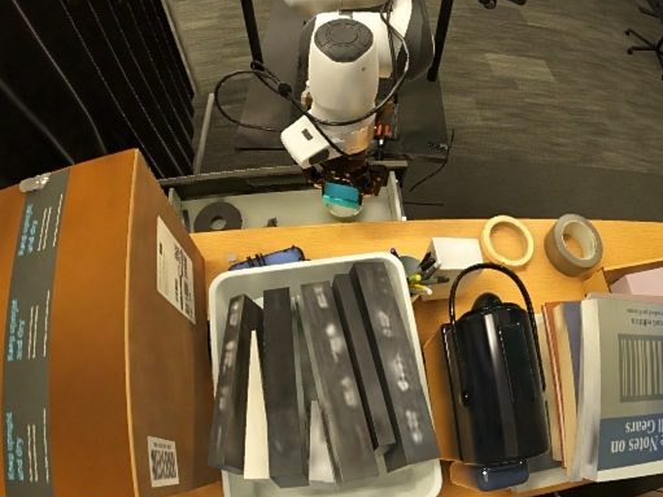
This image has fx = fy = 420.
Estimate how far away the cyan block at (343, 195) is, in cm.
73.2
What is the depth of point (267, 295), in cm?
55.7
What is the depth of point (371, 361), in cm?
48.8
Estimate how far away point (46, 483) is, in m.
0.322
